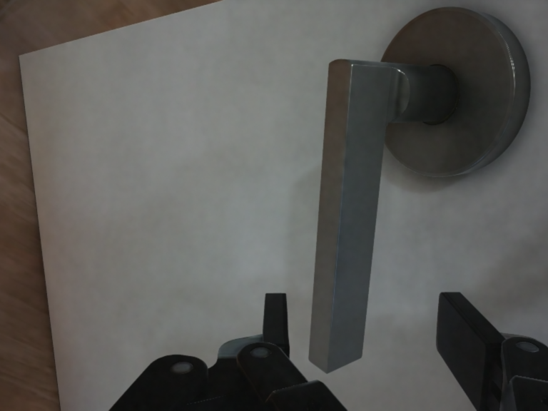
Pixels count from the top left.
### Who's farther from the camera here, the spot at (120, 106) or the spot at (27, 399)?
spot at (27, 399)

### Determine the distance from the spot at (27, 399) to the spot at (290, 281). Report lengths in cm.
98.7

### How much further from the camera does the spot at (56, 326) appear to be than the spot at (290, 281)? Report lengths in cm.
66.1

### Report the depth value at the spot at (372, 367). Report lengths in cm.
25.7

